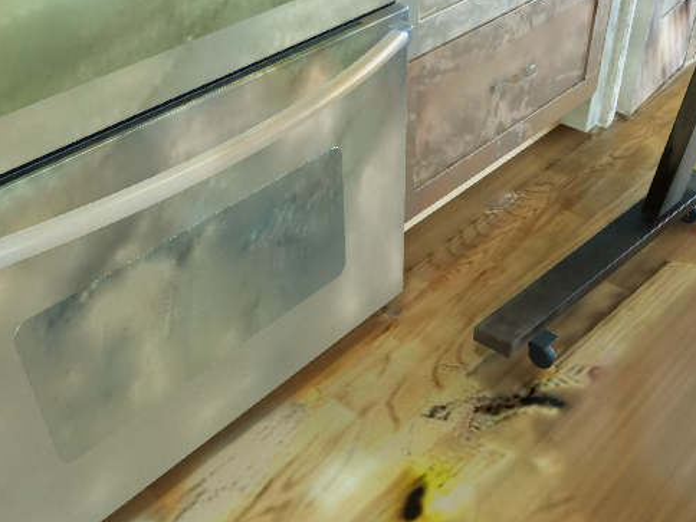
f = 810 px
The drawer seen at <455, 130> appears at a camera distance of 4.6 ft.
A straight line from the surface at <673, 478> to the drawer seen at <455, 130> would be 2.2 ft long.
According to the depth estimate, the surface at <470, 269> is 4.9 ft from the camera.
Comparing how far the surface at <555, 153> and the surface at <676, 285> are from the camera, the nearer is the surface at <676, 285>.
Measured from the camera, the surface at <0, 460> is 2.8 ft away.
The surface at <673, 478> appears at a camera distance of 3.7 ft.
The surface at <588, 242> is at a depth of 4.6 ft.
